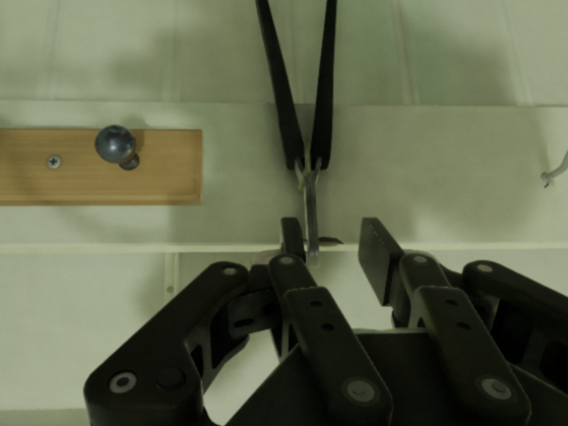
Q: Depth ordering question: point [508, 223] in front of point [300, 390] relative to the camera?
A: nope
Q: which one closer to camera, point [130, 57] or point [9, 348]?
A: point [9, 348]
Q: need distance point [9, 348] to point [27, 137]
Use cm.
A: 12.0 centimeters
